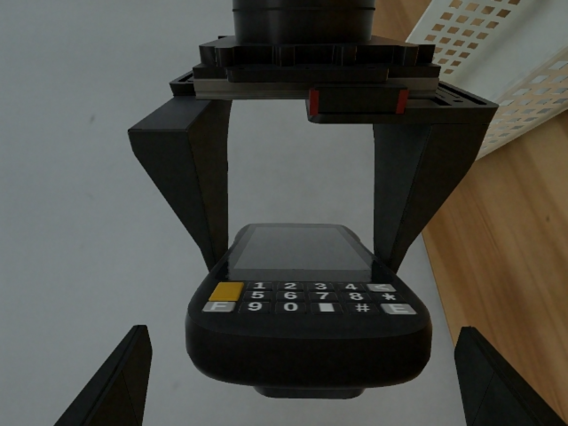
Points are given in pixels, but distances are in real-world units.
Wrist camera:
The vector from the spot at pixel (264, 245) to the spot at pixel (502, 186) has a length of 10.3 in.
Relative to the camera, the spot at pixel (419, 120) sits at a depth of 4.0 in.
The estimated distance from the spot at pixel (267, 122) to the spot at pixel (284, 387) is 17.9 in.
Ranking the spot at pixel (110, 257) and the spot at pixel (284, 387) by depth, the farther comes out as the spot at pixel (110, 257).
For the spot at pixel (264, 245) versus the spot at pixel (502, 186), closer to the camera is the spot at pixel (264, 245).
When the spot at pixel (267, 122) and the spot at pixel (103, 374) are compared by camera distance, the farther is the spot at pixel (267, 122).
